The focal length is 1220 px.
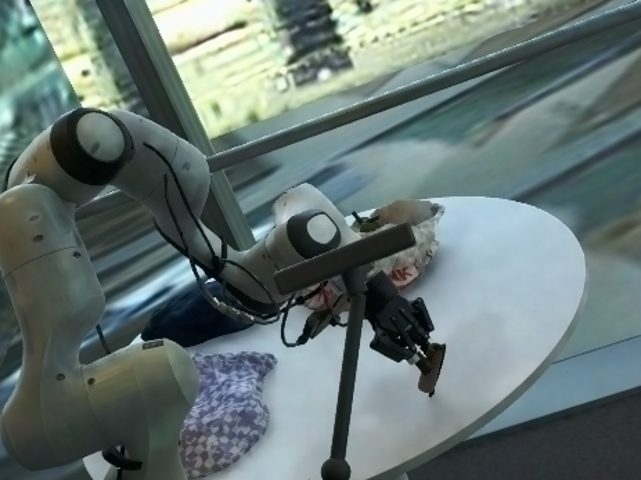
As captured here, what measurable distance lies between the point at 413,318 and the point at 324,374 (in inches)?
12.14

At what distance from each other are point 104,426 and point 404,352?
1.863 feet

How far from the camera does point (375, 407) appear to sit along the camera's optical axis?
80.01 inches

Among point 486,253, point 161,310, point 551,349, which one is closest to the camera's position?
point 551,349

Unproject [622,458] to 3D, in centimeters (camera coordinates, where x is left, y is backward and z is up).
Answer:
(-70.5, -285.0, -51.1)

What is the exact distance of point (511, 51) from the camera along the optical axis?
9.067ft

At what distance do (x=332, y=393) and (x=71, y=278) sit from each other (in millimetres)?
715

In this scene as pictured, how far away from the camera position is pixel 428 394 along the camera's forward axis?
78.95 inches

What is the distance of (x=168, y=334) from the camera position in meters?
2.494

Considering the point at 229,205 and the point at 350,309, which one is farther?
the point at 229,205

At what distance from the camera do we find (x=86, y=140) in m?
1.558

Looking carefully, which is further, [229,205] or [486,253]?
[229,205]

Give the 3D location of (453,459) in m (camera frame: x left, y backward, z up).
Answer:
(-0.337, -3.097, -0.558)

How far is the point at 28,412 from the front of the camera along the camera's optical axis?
1.502 metres

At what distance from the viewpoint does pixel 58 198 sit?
158.3 cm

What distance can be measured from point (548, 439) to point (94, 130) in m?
1.802

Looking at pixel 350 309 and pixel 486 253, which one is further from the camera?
pixel 486 253

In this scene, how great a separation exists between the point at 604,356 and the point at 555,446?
344 millimetres

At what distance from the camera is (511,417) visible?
123.37 inches

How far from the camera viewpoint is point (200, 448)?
2.051 metres

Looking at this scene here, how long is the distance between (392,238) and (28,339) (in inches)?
18.66

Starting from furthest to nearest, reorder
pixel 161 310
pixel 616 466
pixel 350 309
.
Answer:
pixel 616 466
pixel 161 310
pixel 350 309

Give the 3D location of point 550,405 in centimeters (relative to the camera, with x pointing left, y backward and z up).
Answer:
(-58.6, -311.1, -42.3)
